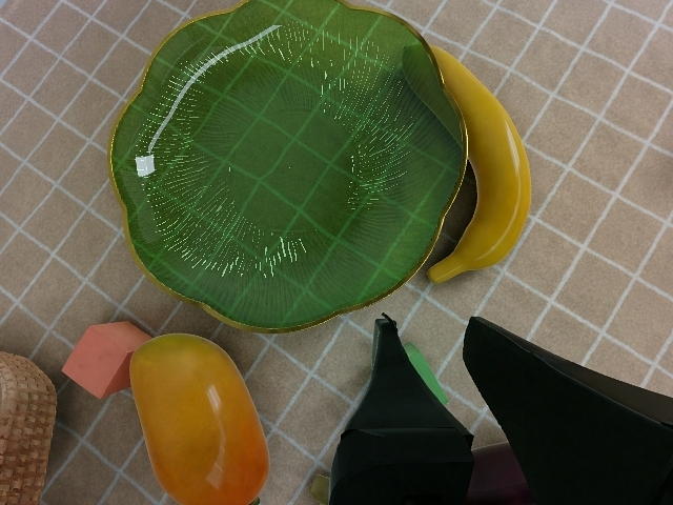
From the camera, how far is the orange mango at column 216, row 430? Roughly 161 mm from the viewpoint.
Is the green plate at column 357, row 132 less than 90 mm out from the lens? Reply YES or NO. NO
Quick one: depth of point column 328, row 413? That's 208 mm.
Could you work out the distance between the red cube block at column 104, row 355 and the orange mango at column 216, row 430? I'd say 97 mm.
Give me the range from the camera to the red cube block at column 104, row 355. The depth is 189 mm.
